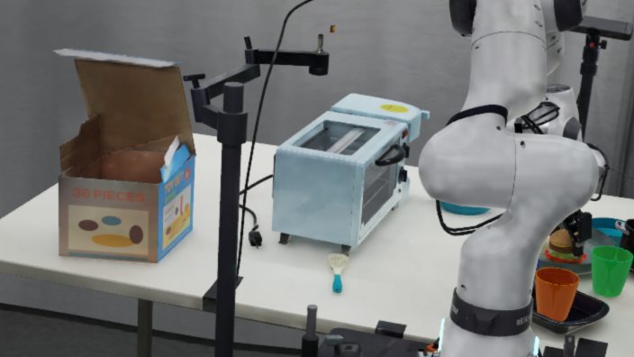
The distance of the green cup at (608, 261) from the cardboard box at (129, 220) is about 0.90 metres.
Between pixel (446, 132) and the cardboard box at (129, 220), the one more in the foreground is pixel (446, 132).
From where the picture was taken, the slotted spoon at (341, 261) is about 2.40 metres away.
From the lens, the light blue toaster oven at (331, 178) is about 2.40 metres away.
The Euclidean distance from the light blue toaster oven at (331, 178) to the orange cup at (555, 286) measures 0.49 metres.
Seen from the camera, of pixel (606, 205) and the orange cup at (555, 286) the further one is pixel (606, 205).
